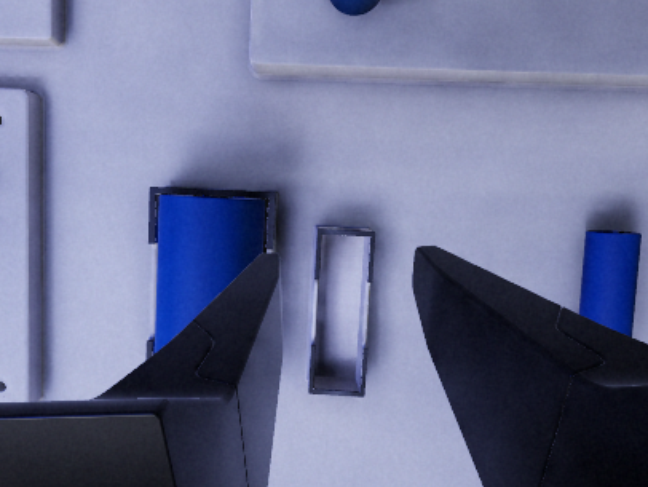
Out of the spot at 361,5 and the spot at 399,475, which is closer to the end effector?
The spot at 361,5
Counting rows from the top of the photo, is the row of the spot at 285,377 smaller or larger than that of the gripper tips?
Larger
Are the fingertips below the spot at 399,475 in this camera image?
No
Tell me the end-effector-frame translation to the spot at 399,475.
Right: 3.0 cm / down: 10.0 cm / forward: 2.8 cm
